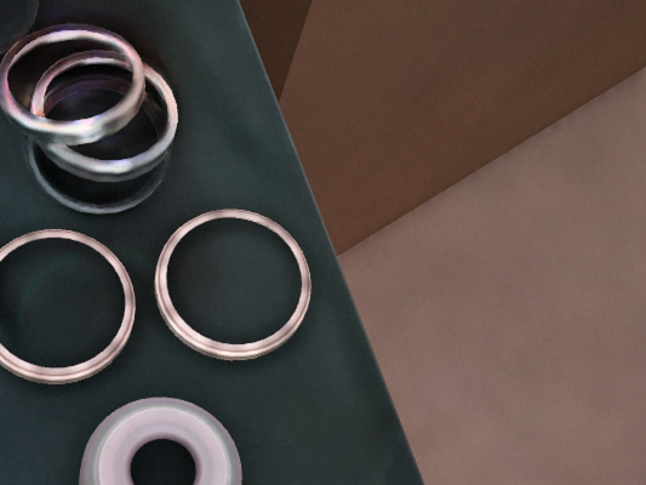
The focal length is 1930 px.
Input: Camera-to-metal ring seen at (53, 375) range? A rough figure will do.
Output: 84 centimetres
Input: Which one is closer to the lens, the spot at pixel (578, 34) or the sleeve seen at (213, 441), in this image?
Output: the sleeve seen at (213, 441)
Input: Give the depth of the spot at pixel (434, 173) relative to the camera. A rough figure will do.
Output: 160 centimetres
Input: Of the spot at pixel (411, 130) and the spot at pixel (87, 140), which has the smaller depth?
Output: the spot at pixel (87, 140)
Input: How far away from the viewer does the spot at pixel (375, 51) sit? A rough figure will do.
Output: 121 centimetres
